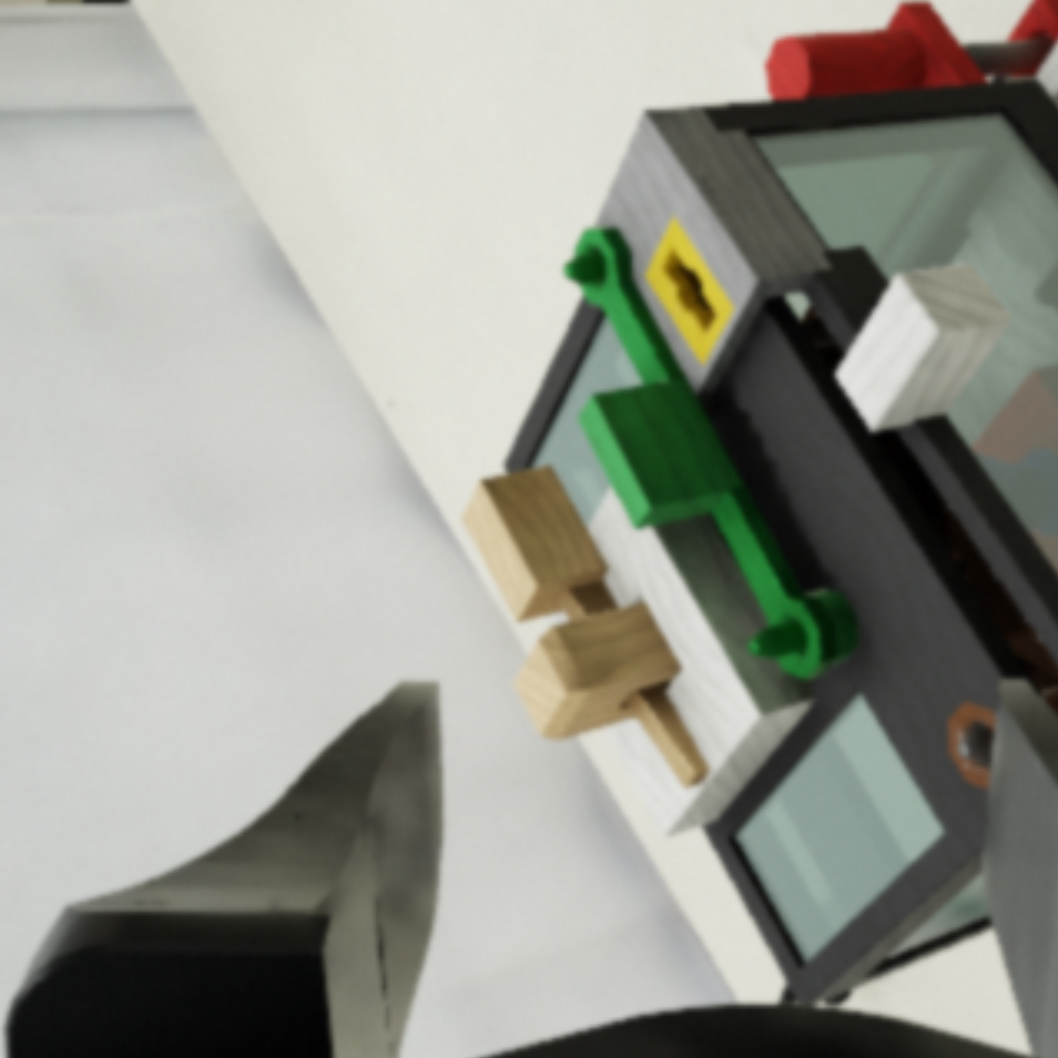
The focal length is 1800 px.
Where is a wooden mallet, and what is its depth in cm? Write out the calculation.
Position in the image: (540, 573)
Edge pixels: (492, 572), (584, 526)
Span in the image = √((584 − 492)² + (572 − 526)²) = 103 px
Actual span ≈ 2.2 cm
Depth = focal length × actual span ÷ span in the image = 1800 × 2.2 ÷ 103 = 38.4 cm
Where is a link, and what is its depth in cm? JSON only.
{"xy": [663, 457], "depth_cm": 33.7}
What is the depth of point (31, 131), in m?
1.00
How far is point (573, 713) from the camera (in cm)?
35.8
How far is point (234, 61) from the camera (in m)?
0.99
